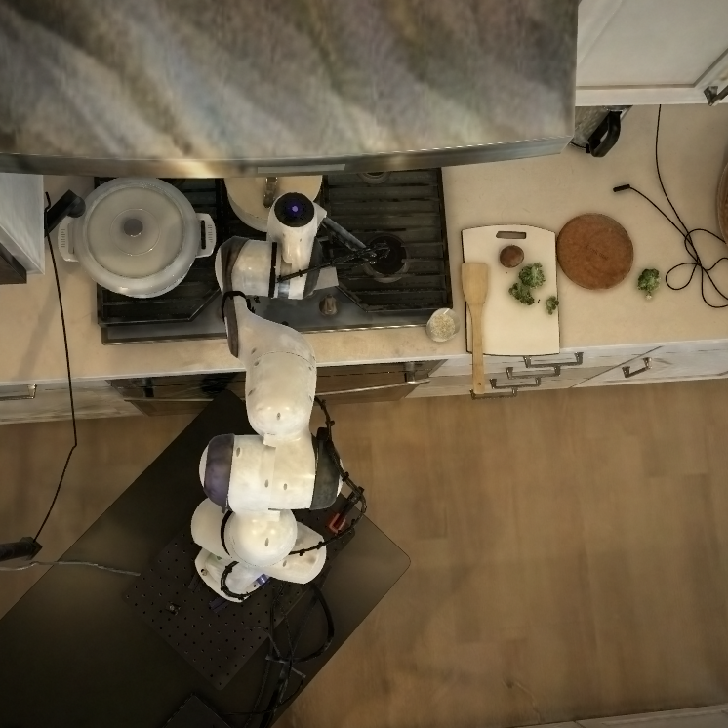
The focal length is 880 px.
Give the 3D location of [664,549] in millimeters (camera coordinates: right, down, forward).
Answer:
(987, 612, 2903)

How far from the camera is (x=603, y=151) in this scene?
1.97 metres

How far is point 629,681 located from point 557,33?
7.526ft

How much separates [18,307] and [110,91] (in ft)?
3.08

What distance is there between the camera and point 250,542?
1347 millimetres

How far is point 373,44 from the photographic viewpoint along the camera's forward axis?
1103 millimetres

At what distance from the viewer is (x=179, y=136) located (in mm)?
1096

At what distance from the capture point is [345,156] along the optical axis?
112.8 centimetres

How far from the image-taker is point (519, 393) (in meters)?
2.94

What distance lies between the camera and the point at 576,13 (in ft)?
3.70

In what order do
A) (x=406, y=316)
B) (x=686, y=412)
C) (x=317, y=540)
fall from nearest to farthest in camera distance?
(x=317, y=540), (x=406, y=316), (x=686, y=412)

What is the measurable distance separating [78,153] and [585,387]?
220.7 centimetres

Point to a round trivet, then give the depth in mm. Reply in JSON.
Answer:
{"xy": [608, 257], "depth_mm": 2043}

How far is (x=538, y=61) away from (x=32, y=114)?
0.64m

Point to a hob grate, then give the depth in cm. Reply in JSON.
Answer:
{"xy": [386, 307], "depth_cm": 192.4}

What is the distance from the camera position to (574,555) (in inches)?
112.89

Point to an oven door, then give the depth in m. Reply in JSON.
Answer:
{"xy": [340, 384], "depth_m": 2.294}

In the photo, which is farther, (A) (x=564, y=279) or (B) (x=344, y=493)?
(B) (x=344, y=493)

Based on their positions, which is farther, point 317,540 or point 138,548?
point 138,548

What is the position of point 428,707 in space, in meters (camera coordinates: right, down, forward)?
(0.201, 1.065, 2.735)

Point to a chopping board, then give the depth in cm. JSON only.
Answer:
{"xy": [501, 311], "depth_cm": 198.9}
